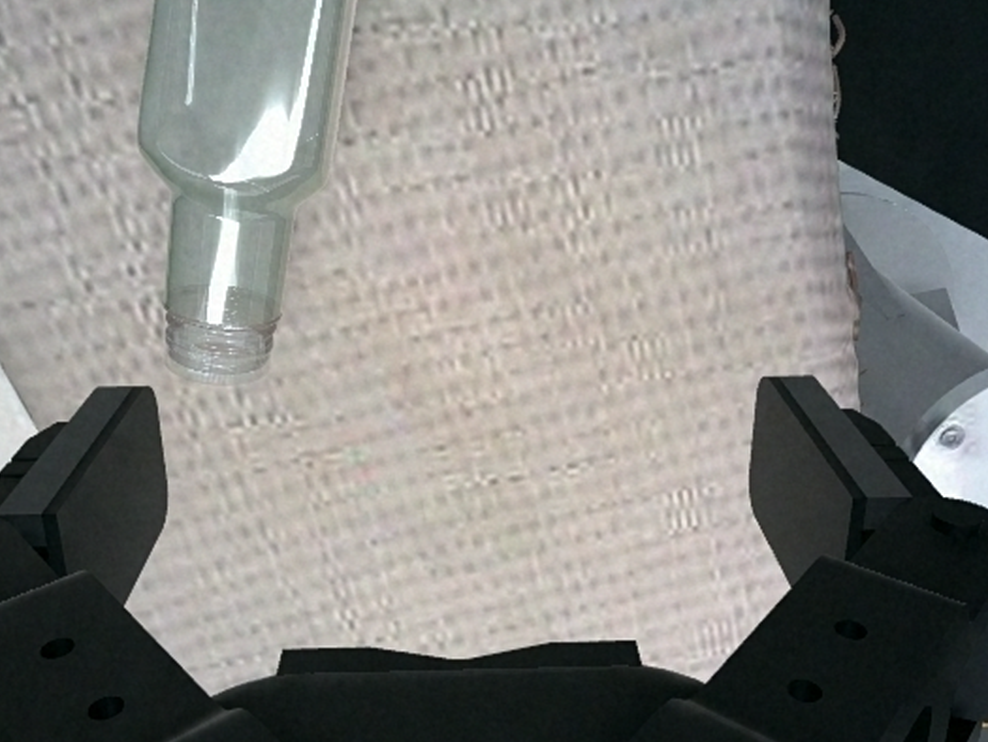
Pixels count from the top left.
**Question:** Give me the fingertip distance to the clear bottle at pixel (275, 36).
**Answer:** The gap is 7.2 inches.

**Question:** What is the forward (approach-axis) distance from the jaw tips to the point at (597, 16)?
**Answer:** 9.2 inches or so.

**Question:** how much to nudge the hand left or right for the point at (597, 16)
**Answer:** My estimate is 1.9 inches to the right.

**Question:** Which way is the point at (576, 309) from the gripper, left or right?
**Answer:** Right, no doubt.

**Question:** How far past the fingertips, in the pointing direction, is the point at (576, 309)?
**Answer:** I'd say 9.1 inches.

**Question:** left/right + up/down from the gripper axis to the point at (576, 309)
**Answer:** You'd move 1.7 inches to the right and 2.6 inches down.

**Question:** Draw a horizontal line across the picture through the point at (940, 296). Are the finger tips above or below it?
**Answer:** In the picture, the finger tips are below the point at (940, 296).

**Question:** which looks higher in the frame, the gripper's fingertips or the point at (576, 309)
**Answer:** In the frame, the point at (576, 309) appears higher than the gripper's fingertips.

